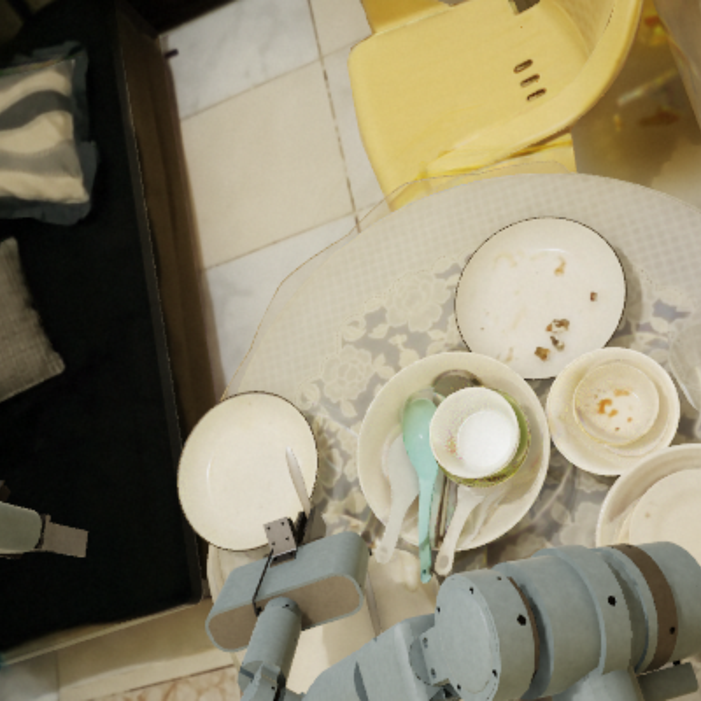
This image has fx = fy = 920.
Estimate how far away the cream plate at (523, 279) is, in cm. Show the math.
True size ≈ 20.1 cm
Edges: (469, 258), (615, 333)
Apparent size = √((615 − 469)² + (333 − 258)²) = 164 px
Depth = focal length × true size / apparent size = 920 × 20.1 / 164 = 112.8 cm
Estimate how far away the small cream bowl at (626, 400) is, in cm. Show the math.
True size ≈ 9.2 cm
Edges: (573, 403), (658, 403)
Apparent size = 658 − 573 = 85 px
Depth = focal length × true size / apparent size = 920 × 9.2 / 85 = 99.6 cm
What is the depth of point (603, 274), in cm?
108.6
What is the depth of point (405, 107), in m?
1.676
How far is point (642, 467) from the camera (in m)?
0.950
